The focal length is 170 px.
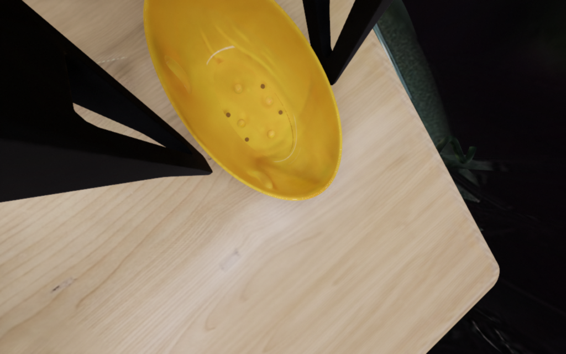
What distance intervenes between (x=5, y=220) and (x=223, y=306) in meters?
0.172

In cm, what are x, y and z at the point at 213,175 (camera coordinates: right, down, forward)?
(-5.8, -0.1, 14.0)

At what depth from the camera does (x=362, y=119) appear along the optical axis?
15.8cm

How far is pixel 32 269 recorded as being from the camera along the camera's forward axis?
0.124 metres

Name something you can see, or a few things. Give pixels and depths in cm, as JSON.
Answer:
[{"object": "yellow soap dish", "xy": [252, 50], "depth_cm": 10.8}]

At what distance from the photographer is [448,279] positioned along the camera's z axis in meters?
0.207

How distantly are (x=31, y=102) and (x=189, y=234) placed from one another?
13.2 centimetres

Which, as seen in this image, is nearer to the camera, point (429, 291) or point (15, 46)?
point (15, 46)

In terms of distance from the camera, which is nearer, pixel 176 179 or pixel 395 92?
pixel 176 179

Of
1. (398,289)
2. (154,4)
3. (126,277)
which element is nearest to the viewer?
(154,4)

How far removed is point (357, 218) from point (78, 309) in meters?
0.252

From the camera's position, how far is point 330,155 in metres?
0.106

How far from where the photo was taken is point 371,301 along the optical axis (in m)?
0.189

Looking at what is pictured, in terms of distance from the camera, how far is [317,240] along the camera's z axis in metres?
0.166

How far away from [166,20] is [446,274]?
349 mm

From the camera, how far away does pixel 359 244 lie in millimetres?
176

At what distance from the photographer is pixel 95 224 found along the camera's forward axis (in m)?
0.128

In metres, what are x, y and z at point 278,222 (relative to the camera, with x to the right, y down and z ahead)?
(-0.004, 0.042, 0.156)
